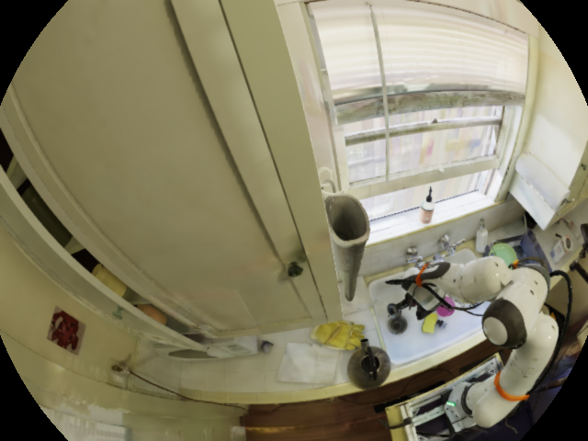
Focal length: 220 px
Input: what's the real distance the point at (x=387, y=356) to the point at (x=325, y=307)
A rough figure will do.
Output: 44 centimetres
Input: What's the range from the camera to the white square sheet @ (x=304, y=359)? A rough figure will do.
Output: 85 centimetres
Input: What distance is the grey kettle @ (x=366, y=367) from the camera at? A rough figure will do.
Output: 75 centimetres
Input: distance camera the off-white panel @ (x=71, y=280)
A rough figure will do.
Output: 36 centimetres
